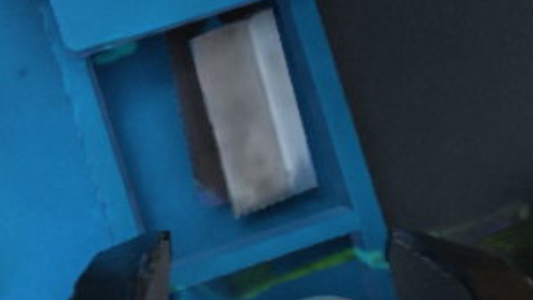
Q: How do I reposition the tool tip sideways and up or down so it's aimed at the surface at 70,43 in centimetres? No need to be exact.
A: left 4 centimetres; up 2 centimetres
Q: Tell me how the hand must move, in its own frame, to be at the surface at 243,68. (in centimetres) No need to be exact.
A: left 0 centimetres; up 2 centimetres; forward 4 centimetres
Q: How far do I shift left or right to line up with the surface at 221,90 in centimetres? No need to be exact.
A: left 1 centimetre
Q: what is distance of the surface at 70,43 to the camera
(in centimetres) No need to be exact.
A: 13 centimetres
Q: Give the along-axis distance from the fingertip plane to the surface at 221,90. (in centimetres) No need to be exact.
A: 4 centimetres
